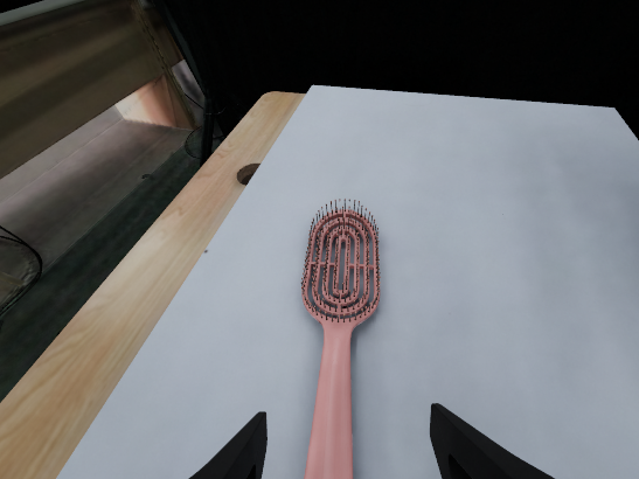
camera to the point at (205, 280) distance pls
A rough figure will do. 10 in
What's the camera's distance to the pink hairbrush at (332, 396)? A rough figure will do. 7 in
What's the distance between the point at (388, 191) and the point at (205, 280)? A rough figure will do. 9 in
